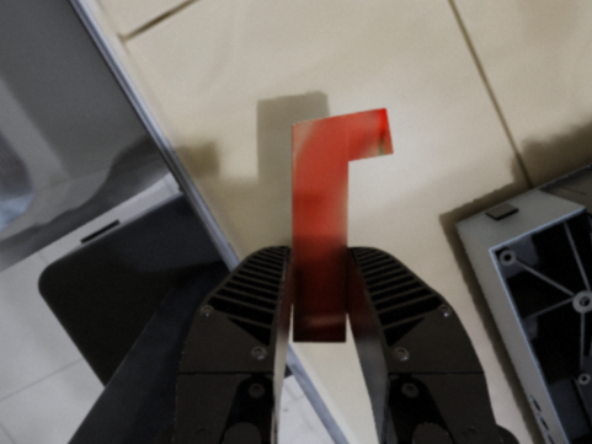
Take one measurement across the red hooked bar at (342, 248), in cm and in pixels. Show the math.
Physical size ≈ 8.4 cm
Edge pixels: (342, 114), (342, 343)
Size in pixels = 343 − 114 = 229 px
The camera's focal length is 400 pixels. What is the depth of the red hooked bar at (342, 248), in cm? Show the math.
Distance = focal length × physical size / size in pixels = 400 × 8.4 / 229 = 14.7 cm
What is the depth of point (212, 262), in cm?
83.1
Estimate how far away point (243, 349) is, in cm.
9.8
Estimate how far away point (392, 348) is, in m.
0.099
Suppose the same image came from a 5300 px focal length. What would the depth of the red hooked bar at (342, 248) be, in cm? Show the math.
Distance = focal length × physical size / size in pixels = 5300 × 8.4 / 229 = 194.4 cm
